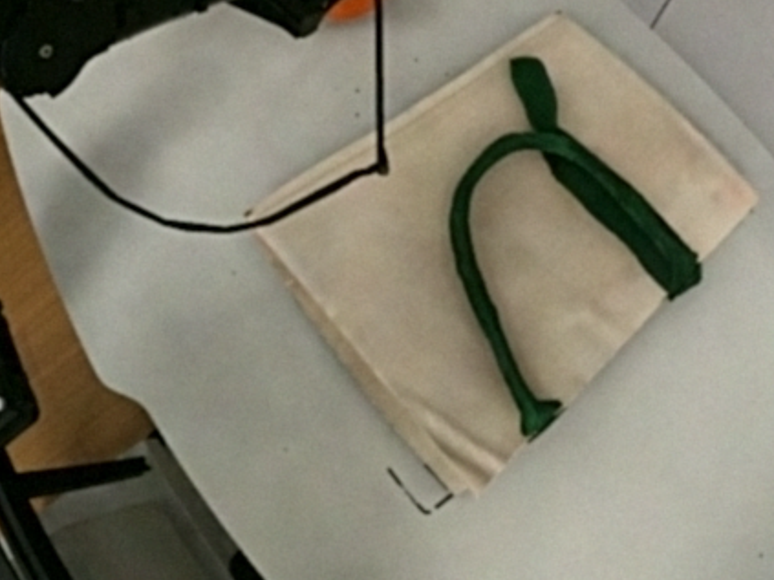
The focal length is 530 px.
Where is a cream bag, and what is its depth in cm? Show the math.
Location: (430, 266)
Edges: (401, 113), (614, 354)
Size in the image = √((614 − 401)² + (354 − 113)²) = 322 px
True size ≈ 24.0 cm
Distance = focal length × true size / size in the image = 530 × 24.0 / 322 = 39.5 cm
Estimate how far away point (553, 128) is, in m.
0.402
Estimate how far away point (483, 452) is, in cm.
29.6
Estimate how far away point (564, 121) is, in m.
0.409
